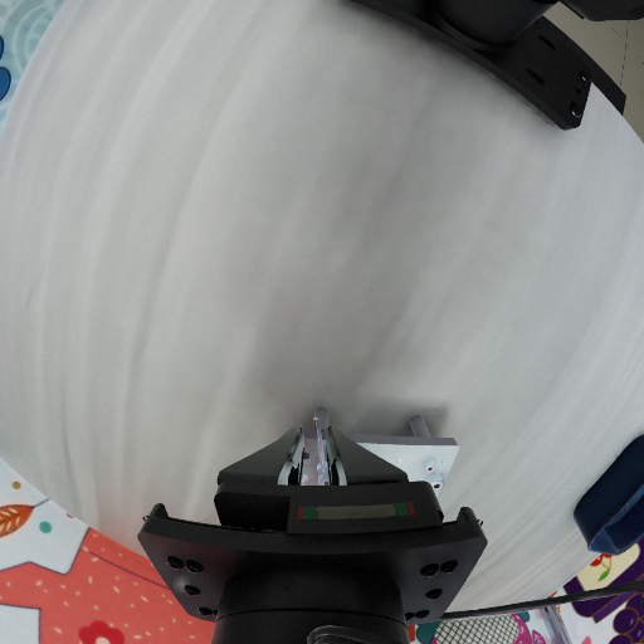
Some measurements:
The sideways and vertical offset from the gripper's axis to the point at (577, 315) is 0.21 m to the right and 0.06 m up.
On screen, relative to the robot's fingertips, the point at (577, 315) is higher.
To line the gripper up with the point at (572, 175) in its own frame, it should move 0.19 m to the right and 0.17 m up.
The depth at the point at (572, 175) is 0.16 m.
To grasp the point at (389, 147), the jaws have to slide right.
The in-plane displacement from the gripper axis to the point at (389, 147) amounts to 0.04 m to the right and 0.16 m up.
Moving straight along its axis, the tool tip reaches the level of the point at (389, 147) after 0.04 m.
